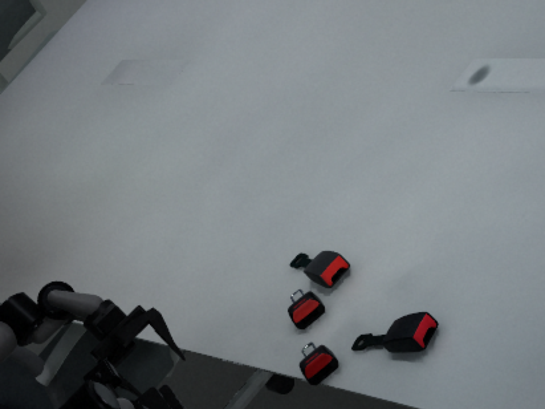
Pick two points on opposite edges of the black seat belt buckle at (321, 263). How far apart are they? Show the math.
Real size ~ 5.2 cm
Opposite edges: (310, 280), (329, 251)
Apparent size = sqrt((329 - 310)**2 + (280 - 251)**2) = 35 px
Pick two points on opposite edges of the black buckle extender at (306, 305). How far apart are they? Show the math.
Real size ~ 5.1 cm
Opposite edges: (290, 317), (318, 297)
Apparent size = sqrt((318 - 290)**2 + (317 - 297)**2) = 34 px
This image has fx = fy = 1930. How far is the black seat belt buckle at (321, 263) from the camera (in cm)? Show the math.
Depth = focal length * real size / apparent size = 1930 * 5.2 / 35 = 286.7 cm
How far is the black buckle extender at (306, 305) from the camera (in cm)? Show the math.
Depth = focal length * real size / apparent size = 1930 * 5.1 / 34 = 289.5 cm
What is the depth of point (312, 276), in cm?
291.0
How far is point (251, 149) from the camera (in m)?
3.429
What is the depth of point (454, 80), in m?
3.145
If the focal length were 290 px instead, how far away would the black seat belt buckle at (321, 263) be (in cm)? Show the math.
Depth = focal length * real size / apparent size = 290 * 5.2 / 35 = 43.1 cm
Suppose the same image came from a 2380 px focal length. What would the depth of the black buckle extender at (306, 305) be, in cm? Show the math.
Depth = focal length * real size / apparent size = 2380 * 5.1 / 34 = 357.0 cm
